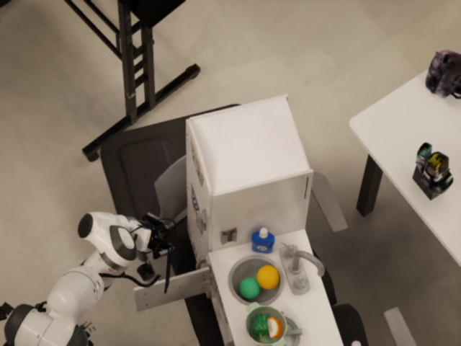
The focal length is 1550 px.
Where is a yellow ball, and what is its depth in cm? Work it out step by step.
Pixel: (269, 277)
Endpoints: (267, 265), (267, 289)
Size in the image = 289 - 265 = 24 px
Real size ≈ 7.0 cm
Distance = focal length × real size / size in the image = 1550 × 7.0 / 24 = 452.1 cm
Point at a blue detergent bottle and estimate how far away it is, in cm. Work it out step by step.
Pixel: (269, 242)
Endpoints: (250, 240), (274, 244)
Size in the image = √((274 - 250)² + (244 - 240)²) = 24 px
Real size ≈ 7.0 cm
Distance = focal length × real size / size in the image = 1550 × 7.0 / 24 = 452.1 cm
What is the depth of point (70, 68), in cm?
586.7
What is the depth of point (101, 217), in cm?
417.0
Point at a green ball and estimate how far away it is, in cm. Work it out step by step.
Pixel: (251, 288)
Endpoints: (249, 277), (249, 299)
Size in the image = 299 - 277 = 22 px
Real size ≈ 6.3 cm
Distance = focal length × real size / size in the image = 1550 × 6.3 / 22 = 443.9 cm
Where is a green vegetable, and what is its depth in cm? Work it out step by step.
Pixel: (258, 329)
Endpoints: (258, 335), (264, 313)
Size in the image = √((264 - 258)² + (335 - 313)²) = 23 px
Real size ≈ 6.5 cm
Distance = focal length × real size / size in the image = 1550 × 6.5 / 23 = 438.0 cm
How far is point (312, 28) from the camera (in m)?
5.960
